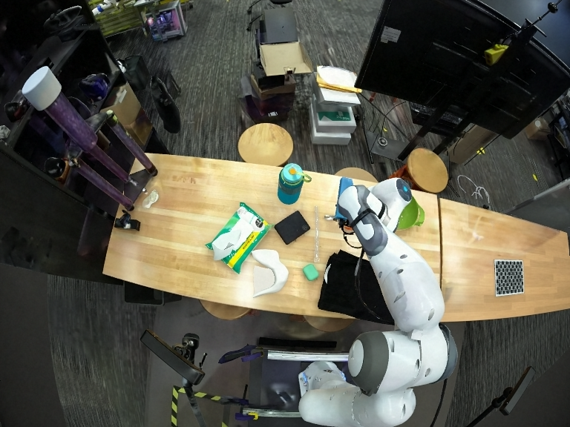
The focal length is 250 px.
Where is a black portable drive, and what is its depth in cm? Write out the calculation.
Position in the image: (290, 225)
Endpoints: (279, 235), (304, 219)
Apparent size = √((304 − 279)² + (235 − 219)²) = 30 px
Actual size ≈ 11.9 cm
Distance = focal length × actual size ÷ apparent size = 250 × 11.9 ÷ 30 = 99.2 cm
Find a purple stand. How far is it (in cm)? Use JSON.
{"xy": [47, 95], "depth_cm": 35.2}
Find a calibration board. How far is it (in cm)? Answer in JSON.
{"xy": [506, 273], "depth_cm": 99.5}
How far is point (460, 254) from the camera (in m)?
1.02
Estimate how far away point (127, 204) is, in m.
0.94
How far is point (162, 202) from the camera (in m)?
1.01
